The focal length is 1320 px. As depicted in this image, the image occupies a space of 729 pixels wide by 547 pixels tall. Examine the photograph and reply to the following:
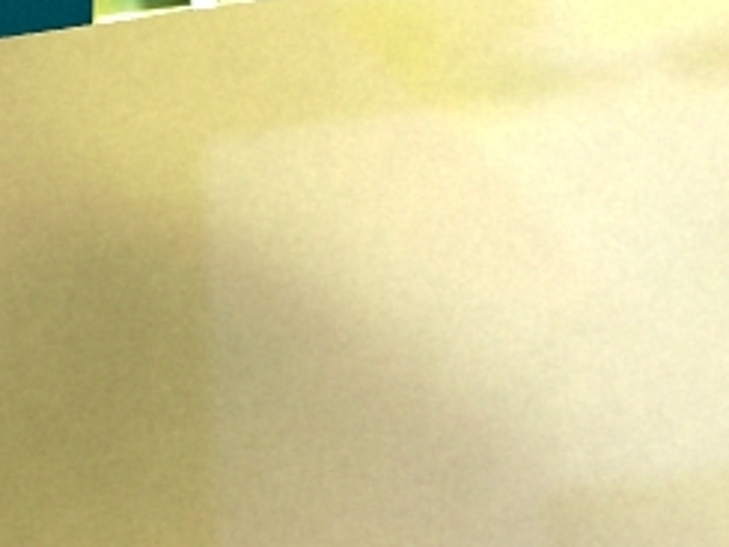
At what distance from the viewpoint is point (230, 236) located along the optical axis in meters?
0.351

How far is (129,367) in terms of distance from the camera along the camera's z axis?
33.9cm

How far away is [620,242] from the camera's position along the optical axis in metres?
0.329

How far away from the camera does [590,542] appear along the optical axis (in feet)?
0.970

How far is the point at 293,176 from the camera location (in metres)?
0.357

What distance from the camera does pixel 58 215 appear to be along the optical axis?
1.195 feet

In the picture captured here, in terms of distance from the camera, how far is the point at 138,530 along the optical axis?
0.319 m

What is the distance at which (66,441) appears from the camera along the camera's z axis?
333mm

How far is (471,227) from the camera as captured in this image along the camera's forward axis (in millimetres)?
339
